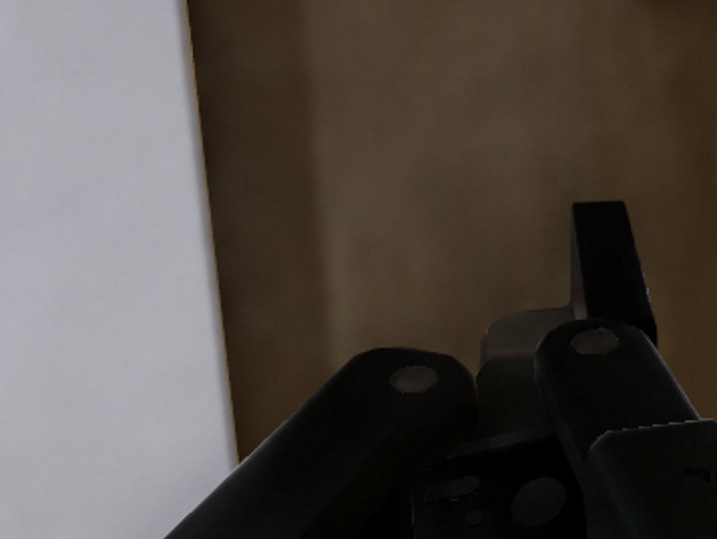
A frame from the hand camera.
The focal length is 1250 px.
| distance from camera to the point at <501, 475> (inches) | 4.7 |
| lens-to-point at <683, 308> distance (inches) | 8.4 |
| distance the point at <683, 308> to the point at <272, 304> (inches) | 3.1 |
| viewer distance to the point at <497, 258> (inches) | 7.5 |
